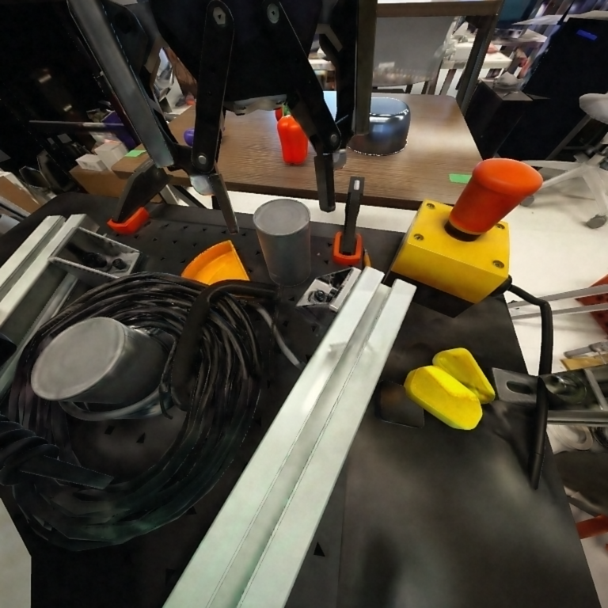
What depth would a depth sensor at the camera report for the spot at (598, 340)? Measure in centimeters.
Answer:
Approx. 88 cm.
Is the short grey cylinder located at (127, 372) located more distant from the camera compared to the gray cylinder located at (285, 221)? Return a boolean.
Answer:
False
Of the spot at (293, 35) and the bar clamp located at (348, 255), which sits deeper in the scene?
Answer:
The bar clamp located at (348, 255).
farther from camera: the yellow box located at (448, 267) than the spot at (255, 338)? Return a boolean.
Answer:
True
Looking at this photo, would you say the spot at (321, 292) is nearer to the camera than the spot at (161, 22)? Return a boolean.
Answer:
False
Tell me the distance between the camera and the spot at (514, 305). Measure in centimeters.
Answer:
Approx. 83 cm.
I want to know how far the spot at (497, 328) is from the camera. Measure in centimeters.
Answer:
Approx. 18 cm.
